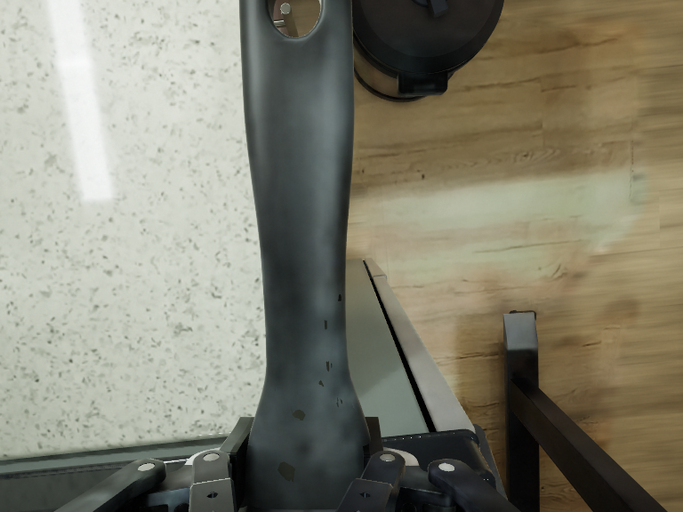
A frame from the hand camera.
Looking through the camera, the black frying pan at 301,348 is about 0.146 metres away.
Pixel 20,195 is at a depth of 0.266 metres.
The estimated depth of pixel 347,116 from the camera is 0.119 metres.
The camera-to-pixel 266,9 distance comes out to 0.115 metres.
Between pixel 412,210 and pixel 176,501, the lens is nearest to pixel 176,501.
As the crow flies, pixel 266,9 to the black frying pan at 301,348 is 0.101 metres.
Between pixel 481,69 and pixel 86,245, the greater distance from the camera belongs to pixel 481,69.
